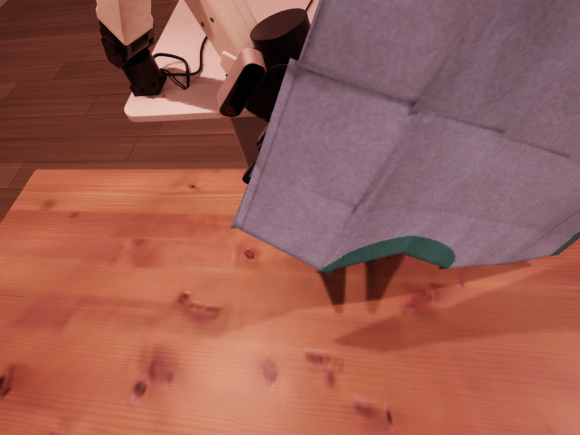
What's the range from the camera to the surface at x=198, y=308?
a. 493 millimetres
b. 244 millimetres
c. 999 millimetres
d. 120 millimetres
a

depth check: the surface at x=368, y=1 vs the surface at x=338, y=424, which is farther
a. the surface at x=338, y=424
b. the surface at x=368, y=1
a

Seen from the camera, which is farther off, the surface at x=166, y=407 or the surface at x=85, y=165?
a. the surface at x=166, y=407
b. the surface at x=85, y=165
b

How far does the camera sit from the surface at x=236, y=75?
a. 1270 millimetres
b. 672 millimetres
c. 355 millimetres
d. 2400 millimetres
c

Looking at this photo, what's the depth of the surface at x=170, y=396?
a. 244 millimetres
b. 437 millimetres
b

